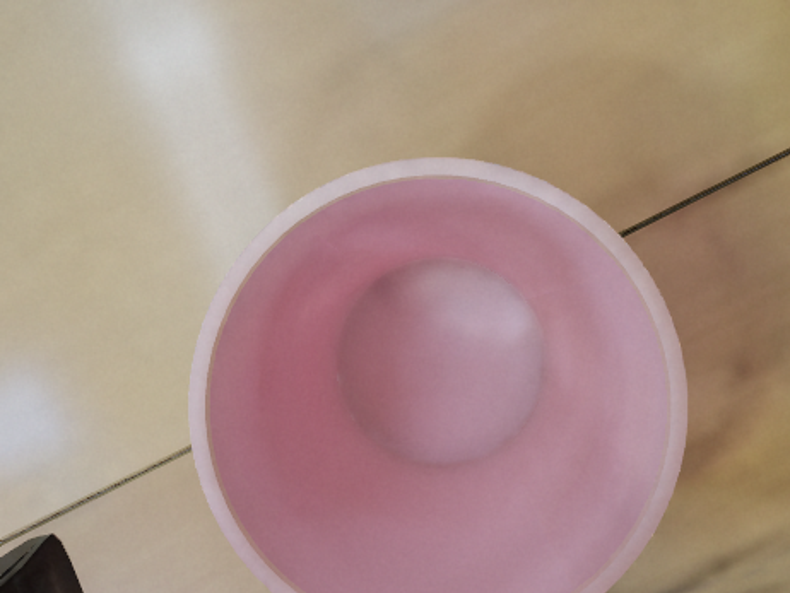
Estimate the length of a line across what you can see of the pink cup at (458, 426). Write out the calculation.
Actual span ≈ 7.6 cm
Endpoints: (261, 229), (614, 582)
Span in the image = √((614 - 261)² + (582 - 229)²) = 499 px
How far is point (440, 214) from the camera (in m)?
0.164
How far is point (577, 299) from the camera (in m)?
0.172
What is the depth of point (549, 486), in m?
0.178
